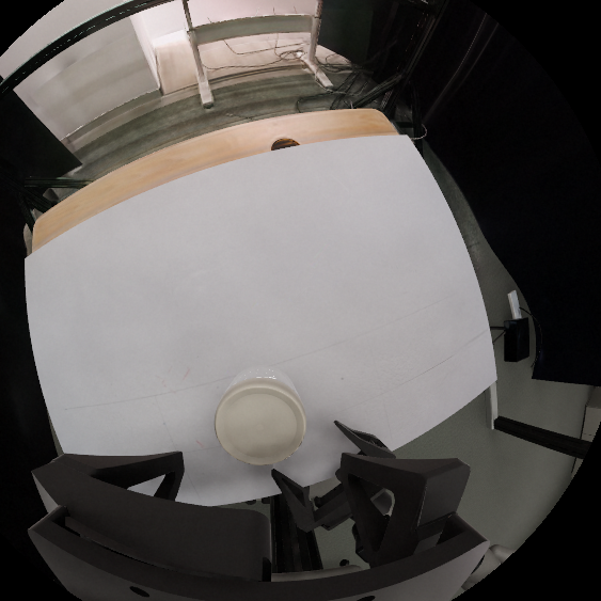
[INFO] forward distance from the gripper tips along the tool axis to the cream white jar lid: 0.079 m
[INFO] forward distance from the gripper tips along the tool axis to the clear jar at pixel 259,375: 0.106 m
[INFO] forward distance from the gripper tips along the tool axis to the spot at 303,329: 0.187 m
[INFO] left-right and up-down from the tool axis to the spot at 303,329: 0.050 m to the right; 0.075 m up
